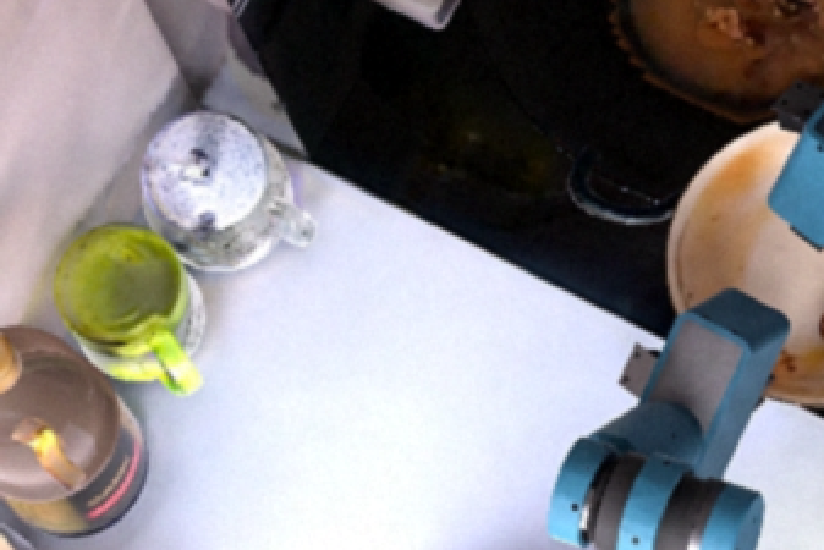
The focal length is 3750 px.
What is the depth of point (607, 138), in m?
2.39
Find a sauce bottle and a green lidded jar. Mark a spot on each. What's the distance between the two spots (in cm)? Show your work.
Sauce bottle: at (50, 429), depth ≈ 229.2 cm
Green lidded jar: at (108, 279), depth ≈ 242.1 cm
Difference in the image plane ≈ 8.8 cm
Depth difference = 242.1 − 229.2 = 12.9 cm
Total distance = √(difference in the image plane² + depth difference²) = √(8.8² + 12.9²) = 15.6 cm
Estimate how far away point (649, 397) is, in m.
2.10
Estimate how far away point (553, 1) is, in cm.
245.3
